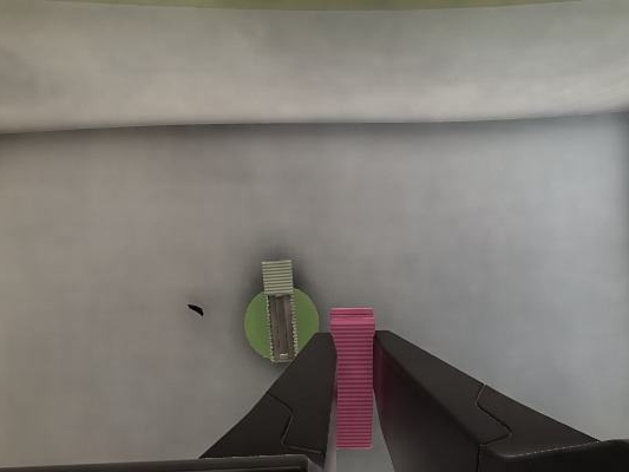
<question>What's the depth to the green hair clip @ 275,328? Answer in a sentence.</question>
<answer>It's roughly 0.151 meters from the lens.</answer>
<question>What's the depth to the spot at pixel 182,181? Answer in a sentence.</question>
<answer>It's roughly 0.164 meters from the lens.</answer>
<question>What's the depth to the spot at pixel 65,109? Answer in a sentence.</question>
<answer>It's roughly 0.140 meters from the lens.</answer>
